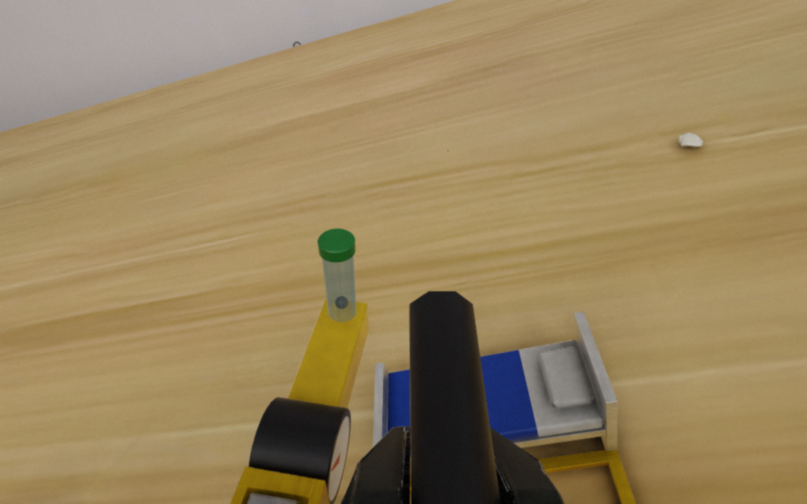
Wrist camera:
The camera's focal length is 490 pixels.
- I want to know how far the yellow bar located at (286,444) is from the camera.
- 115 millimetres.
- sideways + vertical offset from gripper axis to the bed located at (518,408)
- 49 millimetres right, then 88 millimetres down.
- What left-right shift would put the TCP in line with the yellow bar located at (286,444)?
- 35 millimetres left.
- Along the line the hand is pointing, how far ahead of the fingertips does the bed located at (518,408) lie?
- 115 millimetres.
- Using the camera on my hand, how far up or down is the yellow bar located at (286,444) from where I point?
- 10 millimetres down.
